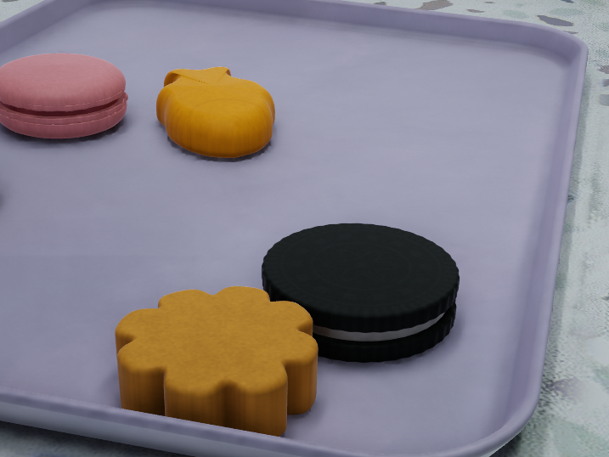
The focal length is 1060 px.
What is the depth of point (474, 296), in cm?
26.3
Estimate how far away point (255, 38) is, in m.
0.438
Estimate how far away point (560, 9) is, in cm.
52.1
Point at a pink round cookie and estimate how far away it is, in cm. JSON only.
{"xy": [62, 83], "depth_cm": 32.6}
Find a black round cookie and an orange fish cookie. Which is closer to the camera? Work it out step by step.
Black round cookie: pixel (343, 273), depth ≈ 24.3 cm
Orange fish cookie: pixel (227, 116), depth ≈ 32.4 cm
Comparison: 24.3 < 32.4
Answer: black round cookie
